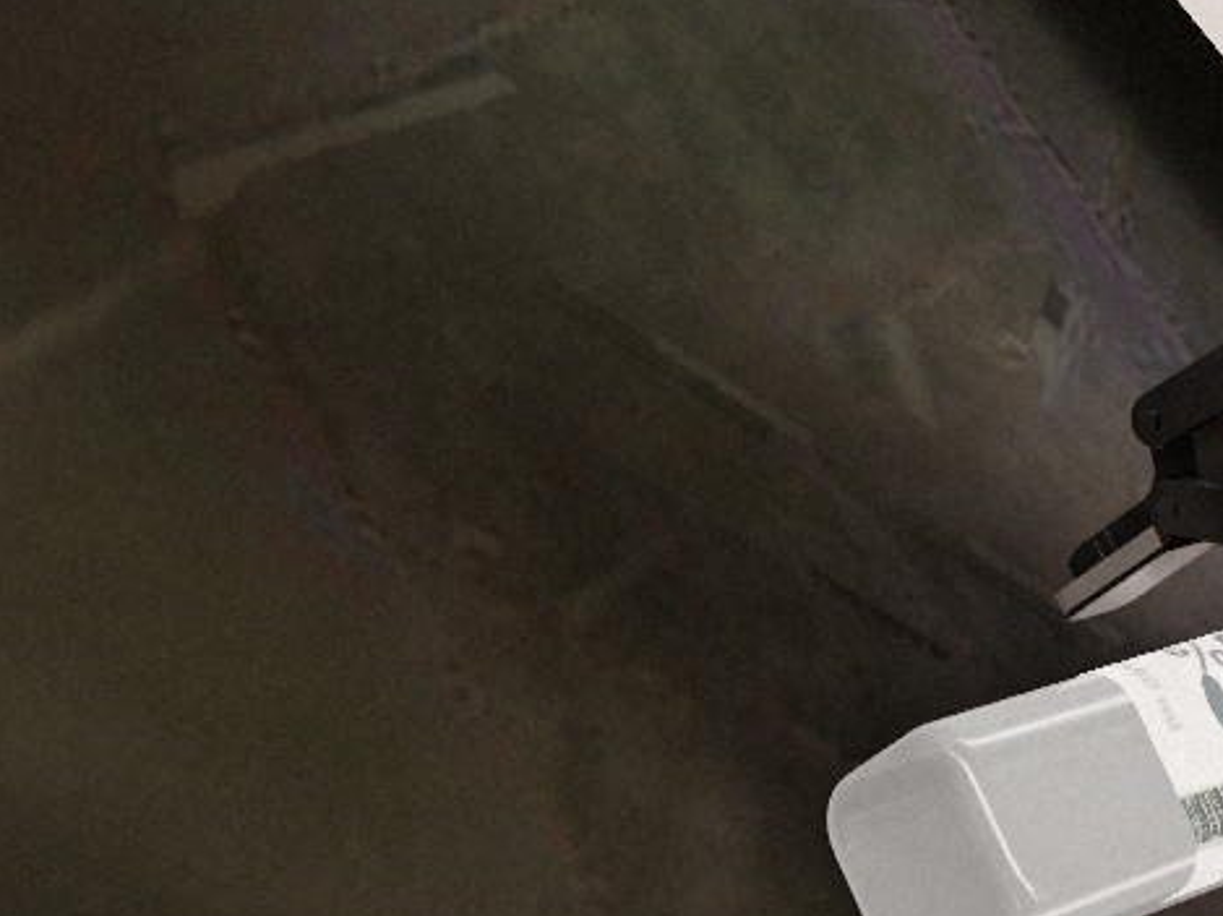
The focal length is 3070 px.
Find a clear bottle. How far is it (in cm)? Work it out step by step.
Pixel: (1208, 732)
Endpoints: (1062, 681), (1152, 913)
Size in pixels = √((1152 - 1062)² + (913 - 681)²) = 249 px
Real size ≈ 5.7 cm
Depth = focal length × real size / size in pixels = 3070 × 5.7 / 249 = 70.3 cm
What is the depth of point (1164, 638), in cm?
76.1
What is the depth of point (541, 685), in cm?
65.6
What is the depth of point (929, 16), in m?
0.808
